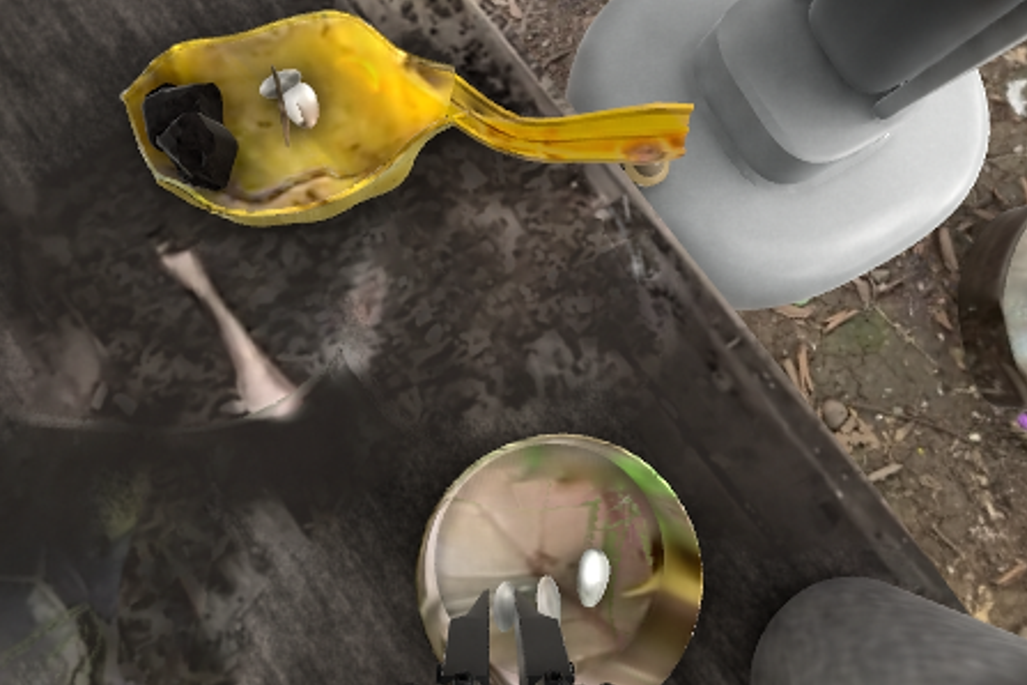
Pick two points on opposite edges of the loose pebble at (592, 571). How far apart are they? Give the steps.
Physical size ≈ 2.3 cm
Opposite edges: (592, 547), (592, 606)
Apparent size = 606 − 547 = 59 px
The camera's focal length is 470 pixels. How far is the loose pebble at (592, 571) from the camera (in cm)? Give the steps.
Distance = focal length × physical size ÷ apparent size = 470 × 2.3 ÷ 59 = 18.3 cm
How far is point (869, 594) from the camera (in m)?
0.18
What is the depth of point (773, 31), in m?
0.58
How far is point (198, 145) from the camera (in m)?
0.20
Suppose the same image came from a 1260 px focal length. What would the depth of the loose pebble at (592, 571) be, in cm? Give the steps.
Distance = focal length × physical size ÷ apparent size = 1260 × 2.3 ÷ 59 = 49.1 cm
